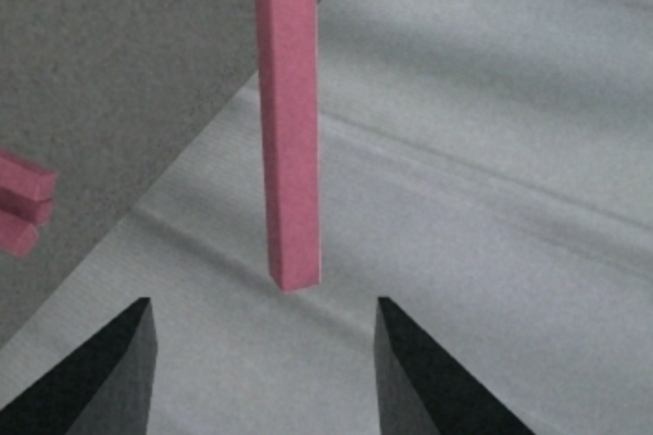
- Say the depth of pixel (x=474, y=215). I need it in m. Answer in a sentence.
- From the lens, pixel (x=474, y=215) is about 0.474 metres away.
- Should the TCP slide left or right to align with pixel (x=474, y=215)? Answer in a sentence.
- To grasp pixel (x=474, y=215), the jaws have to slide right.
- Could you estimate how far pixel (x=279, y=355) is from the fingertips of the gripper, in m? Answer in a sentence.
- Pixel (x=279, y=355) sits 0.355 metres from the gripper's fingertips.
